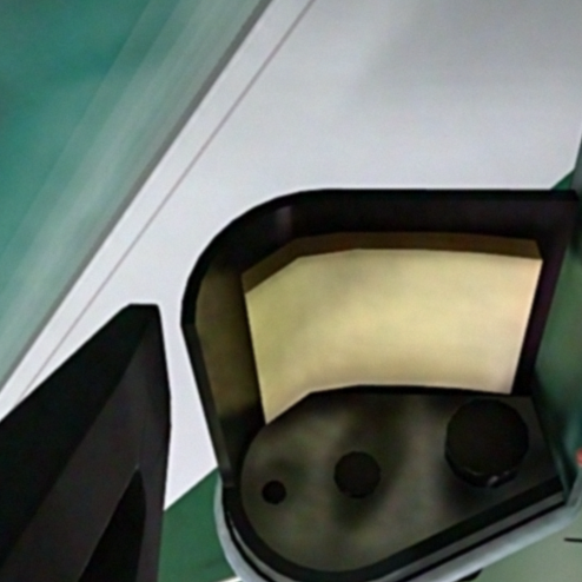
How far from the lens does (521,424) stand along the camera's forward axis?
0.371ft

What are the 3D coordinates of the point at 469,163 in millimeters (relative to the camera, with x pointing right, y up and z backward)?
(23, 17, -155)

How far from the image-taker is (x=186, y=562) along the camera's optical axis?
0.362 m

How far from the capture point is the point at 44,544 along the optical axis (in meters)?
0.074

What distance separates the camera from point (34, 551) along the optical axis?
7.2cm

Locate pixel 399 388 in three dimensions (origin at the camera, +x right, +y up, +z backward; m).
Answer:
(0.011, -0.009, -0.118)

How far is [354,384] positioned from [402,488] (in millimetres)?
11

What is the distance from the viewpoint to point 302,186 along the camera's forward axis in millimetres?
161

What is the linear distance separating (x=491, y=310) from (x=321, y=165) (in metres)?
0.060

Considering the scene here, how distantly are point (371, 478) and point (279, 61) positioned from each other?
0.051 metres

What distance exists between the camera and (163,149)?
154mm

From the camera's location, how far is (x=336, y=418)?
118 millimetres

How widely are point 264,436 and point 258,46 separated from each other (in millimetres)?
46

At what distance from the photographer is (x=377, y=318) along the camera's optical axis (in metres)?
0.103
